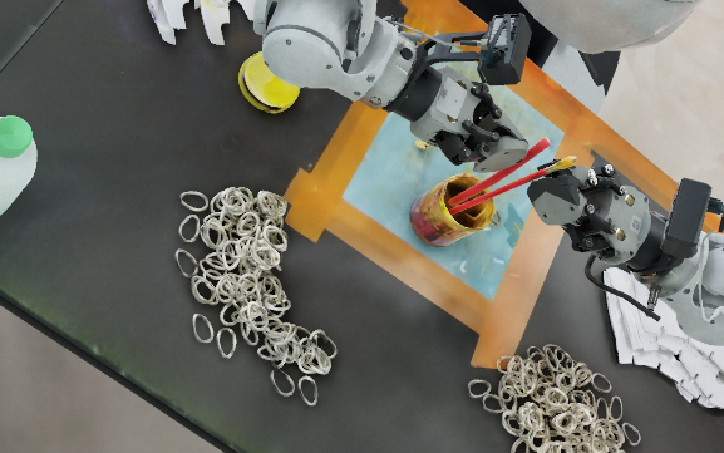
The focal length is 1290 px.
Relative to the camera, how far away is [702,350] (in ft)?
5.026

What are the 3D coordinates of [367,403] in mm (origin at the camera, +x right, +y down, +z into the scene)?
(6, 181, 1341)

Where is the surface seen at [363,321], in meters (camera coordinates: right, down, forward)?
(0.002, 0.100, 1.363)

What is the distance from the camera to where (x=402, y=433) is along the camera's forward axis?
1.350 metres

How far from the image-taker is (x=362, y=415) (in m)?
1.334

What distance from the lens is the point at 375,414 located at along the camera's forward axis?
1.342 m

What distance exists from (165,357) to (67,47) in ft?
1.047

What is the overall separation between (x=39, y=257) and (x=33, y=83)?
0.172m

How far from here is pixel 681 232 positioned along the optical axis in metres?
1.152

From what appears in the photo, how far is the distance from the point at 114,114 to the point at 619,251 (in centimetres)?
51.3

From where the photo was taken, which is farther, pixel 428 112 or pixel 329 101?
pixel 329 101

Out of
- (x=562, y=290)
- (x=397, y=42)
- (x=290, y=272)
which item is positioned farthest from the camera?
(x=562, y=290)

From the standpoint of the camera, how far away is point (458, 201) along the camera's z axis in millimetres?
1383

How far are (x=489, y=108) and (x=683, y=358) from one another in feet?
1.492

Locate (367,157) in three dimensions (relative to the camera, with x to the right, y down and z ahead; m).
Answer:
(0.006, -0.076, 1.418)

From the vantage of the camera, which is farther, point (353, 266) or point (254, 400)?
point (353, 266)

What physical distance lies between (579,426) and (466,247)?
0.237 metres

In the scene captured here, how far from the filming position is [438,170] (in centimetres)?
145.7

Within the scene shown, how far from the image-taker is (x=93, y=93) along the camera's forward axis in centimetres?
129.0

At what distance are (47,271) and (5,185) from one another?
187 millimetres

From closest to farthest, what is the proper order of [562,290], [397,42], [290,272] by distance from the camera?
[397,42]
[290,272]
[562,290]

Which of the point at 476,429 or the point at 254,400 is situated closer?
the point at 254,400

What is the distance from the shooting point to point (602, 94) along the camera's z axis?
7.078 feet
